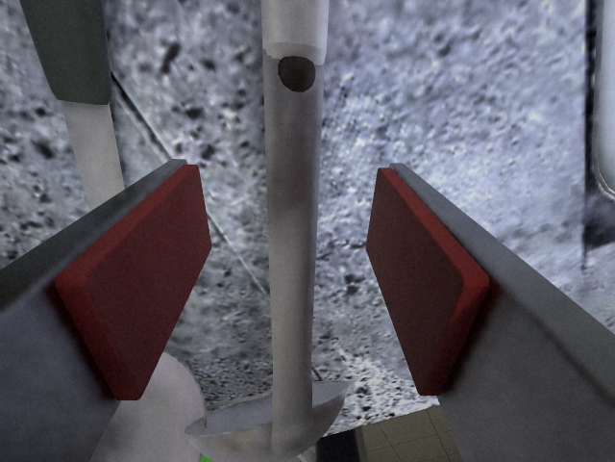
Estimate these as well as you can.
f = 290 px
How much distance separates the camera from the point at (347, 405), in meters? 0.224 m.
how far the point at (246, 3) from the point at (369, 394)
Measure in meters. 0.245 m.
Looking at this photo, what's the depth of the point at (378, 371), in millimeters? 204 mm.
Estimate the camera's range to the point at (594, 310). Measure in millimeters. 181 mm.
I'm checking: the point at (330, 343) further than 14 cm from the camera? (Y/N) Y.
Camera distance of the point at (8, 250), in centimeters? 15.0 cm.
